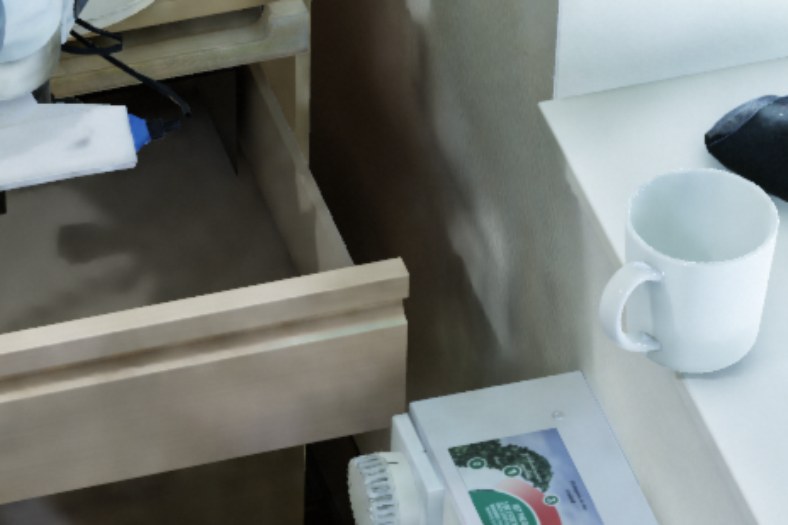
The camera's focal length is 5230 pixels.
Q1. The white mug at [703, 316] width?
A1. approx. 0.1 meters

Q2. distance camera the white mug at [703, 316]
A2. approx. 3.2 meters

